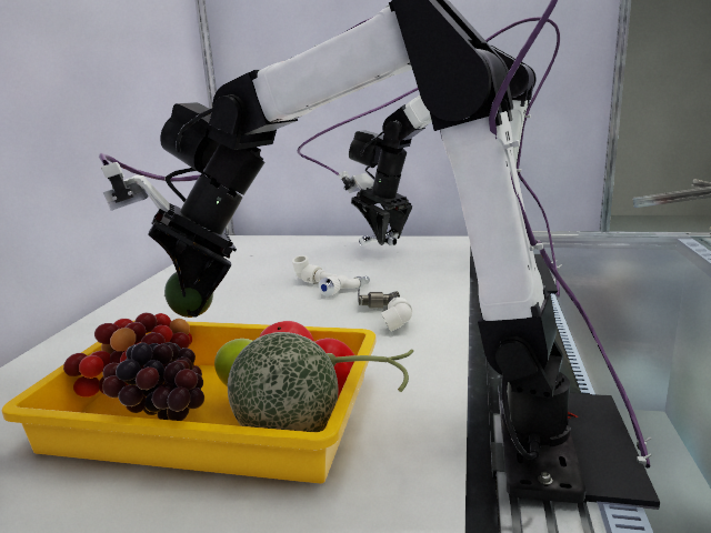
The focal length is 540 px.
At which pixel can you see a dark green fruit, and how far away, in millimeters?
(178, 298), 647 millimeters

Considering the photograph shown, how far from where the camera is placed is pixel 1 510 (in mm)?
522

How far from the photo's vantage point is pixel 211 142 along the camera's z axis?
25.70 inches

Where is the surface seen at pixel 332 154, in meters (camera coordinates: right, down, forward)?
(-0.061, -0.301, 1.453)

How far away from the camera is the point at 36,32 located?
0.888 meters

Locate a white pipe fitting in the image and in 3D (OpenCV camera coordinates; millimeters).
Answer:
(399, 315), at (69, 78, 849)

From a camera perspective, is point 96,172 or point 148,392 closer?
point 148,392

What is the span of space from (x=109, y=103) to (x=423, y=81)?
82.3cm

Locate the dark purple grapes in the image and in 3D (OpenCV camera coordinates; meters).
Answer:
(150, 376), at (-0.205, 0.111, 0.541)

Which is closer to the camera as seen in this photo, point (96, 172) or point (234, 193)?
point (234, 193)

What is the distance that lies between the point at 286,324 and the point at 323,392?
16.9cm

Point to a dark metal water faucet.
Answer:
[383,299]

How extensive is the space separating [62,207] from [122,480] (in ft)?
1.912

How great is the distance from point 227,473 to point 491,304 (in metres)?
0.320

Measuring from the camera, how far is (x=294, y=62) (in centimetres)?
55.6

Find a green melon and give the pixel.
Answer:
(284, 363)

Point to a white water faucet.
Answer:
(324,279)

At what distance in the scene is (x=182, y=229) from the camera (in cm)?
64.6

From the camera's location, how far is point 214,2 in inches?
54.89

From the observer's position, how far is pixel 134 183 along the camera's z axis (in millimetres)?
619

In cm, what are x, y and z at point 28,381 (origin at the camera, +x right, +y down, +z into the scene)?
(-46.5, 16.3, 76.7)

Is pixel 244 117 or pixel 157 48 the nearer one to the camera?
pixel 244 117

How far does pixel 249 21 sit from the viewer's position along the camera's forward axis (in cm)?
138.9
